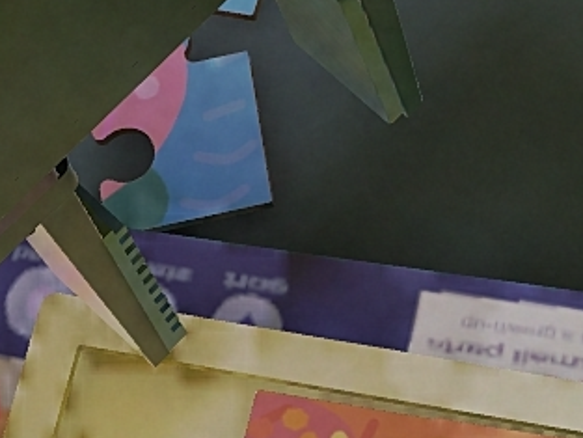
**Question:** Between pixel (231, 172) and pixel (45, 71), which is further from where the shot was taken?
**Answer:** Pixel (231, 172)

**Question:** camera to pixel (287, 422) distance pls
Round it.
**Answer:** 70 cm

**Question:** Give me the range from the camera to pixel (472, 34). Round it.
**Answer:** 77 cm

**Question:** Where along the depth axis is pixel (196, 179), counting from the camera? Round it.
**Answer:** 76 cm

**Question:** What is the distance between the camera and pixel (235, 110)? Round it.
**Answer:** 77 cm

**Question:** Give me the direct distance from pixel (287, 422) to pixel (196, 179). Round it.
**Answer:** 8 cm

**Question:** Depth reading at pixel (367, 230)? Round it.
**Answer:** 76 cm

